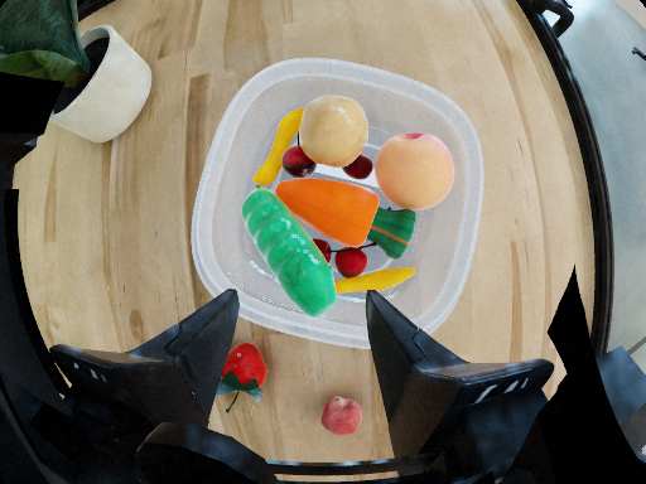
TCP-closest the orange carrot at pixel x=352, y=218 or the tan produce: orange carrot
distance from fingertips to the green vegetable at pixel x=284, y=236 (millimeters): 44
L/R of the pinkish red fruit at pixel x=333, y=412 w.r.t. gripper: right
